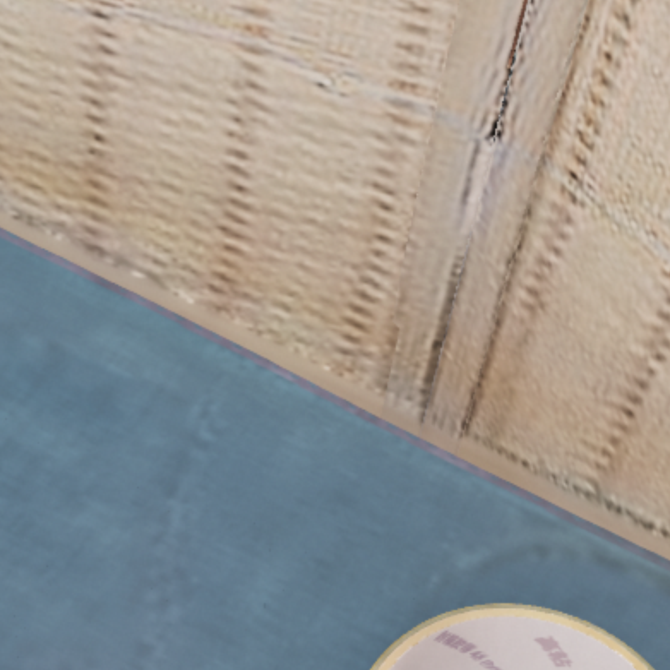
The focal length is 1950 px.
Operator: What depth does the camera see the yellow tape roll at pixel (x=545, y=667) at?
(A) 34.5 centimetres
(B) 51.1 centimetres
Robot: (B) 51.1 centimetres
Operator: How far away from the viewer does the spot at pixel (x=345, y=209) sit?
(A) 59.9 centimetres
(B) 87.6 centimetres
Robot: (B) 87.6 centimetres
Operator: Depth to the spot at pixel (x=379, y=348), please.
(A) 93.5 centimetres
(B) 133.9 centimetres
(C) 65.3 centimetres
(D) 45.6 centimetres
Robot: (A) 93.5 centimetres
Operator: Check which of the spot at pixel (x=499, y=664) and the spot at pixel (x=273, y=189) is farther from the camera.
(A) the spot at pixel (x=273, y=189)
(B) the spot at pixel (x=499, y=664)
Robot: (A) the spot at pixel (x=273, y=189)
